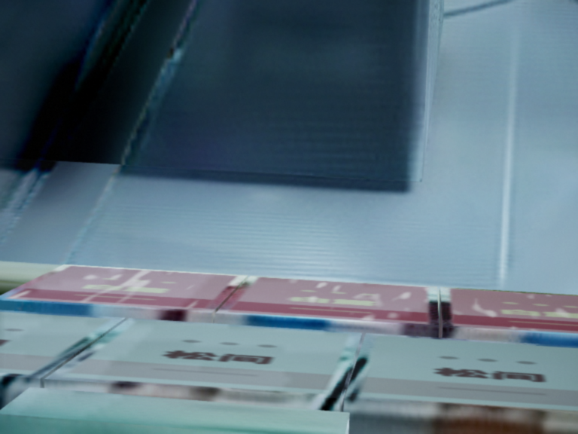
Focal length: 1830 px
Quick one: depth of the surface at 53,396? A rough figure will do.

I'd say 26 centimeters.

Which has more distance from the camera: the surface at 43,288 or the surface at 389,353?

Looks like the surface at 43,288.

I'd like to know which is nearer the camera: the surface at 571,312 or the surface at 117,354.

Going with the surface at 117,354.

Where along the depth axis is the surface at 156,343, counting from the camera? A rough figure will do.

Looks like 38 centimeters.

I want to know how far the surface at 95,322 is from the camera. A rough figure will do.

Close to 41 centimeters.

